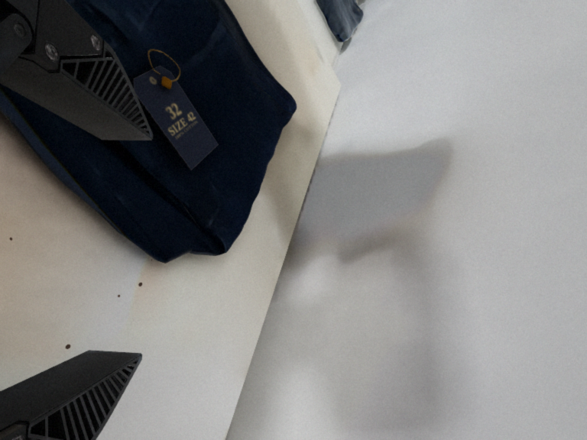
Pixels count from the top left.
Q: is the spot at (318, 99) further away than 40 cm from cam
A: yes
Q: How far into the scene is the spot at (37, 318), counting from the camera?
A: Roughly 22.5 cm.
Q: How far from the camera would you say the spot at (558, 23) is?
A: Somewhere near 48.2 cm.
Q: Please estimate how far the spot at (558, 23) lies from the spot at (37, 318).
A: ~71.0 cm
